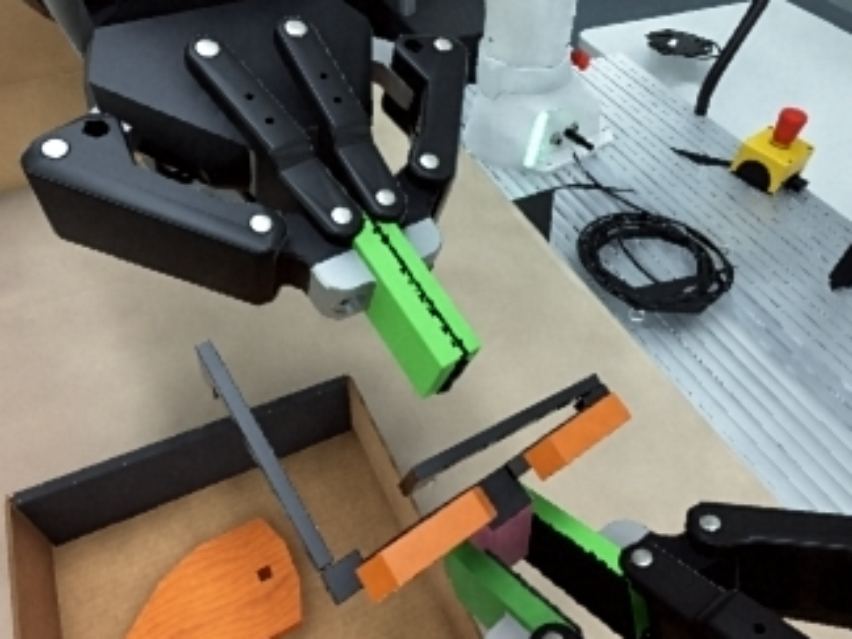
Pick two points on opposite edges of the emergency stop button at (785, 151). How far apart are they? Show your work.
True size ≈ 10.2 cm
Edges: (738, 151), (815, 151)
Apparent size = 815 - 738 = 77 px
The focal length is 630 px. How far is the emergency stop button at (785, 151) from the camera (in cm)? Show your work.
Distance from the camera = focal length * true size / apparent size = 630 * 10.2 / 77 = 83.5 cm
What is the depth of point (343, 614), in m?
0.35
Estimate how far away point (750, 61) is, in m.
1.25
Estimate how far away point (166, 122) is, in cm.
15.9
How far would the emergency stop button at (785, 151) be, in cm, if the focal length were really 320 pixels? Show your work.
Distance from the camera = focal length * true size / apparent size = 320 * 10.2 / 77 = 42.4 cm
